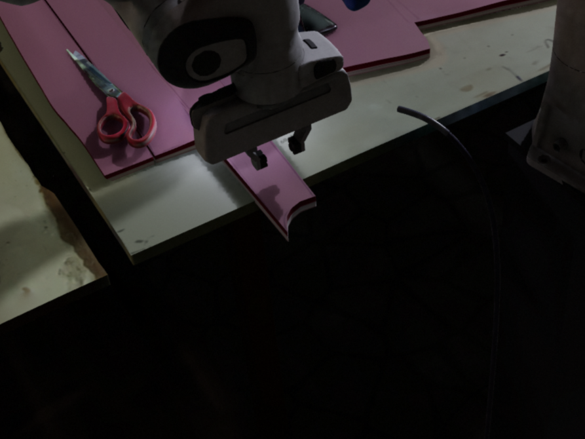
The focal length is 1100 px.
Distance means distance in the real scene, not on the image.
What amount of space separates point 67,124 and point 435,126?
523 millimetres

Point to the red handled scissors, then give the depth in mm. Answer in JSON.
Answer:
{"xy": [111, 90], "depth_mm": 1534}

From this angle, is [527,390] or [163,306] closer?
[527,390]

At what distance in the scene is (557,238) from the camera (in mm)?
1459

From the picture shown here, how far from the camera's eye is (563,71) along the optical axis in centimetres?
131.8

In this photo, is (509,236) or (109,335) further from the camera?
(109,335)

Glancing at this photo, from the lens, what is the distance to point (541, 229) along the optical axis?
1485mm

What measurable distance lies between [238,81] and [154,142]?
9.86 inches

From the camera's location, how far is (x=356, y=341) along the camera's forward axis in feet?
7.745

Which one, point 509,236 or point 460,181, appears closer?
point 509,236

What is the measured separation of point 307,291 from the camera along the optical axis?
2.469 meters

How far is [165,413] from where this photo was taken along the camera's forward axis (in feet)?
7.428

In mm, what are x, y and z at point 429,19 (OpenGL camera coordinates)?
(203, 296, -1633)

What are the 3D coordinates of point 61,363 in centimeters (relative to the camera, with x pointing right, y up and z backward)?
(-50.1, -31.2, -237.6)

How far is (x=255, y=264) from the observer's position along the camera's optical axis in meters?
1.832

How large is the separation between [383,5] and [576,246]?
18.96 inches

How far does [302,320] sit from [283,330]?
0.048m

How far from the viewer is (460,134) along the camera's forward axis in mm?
2806
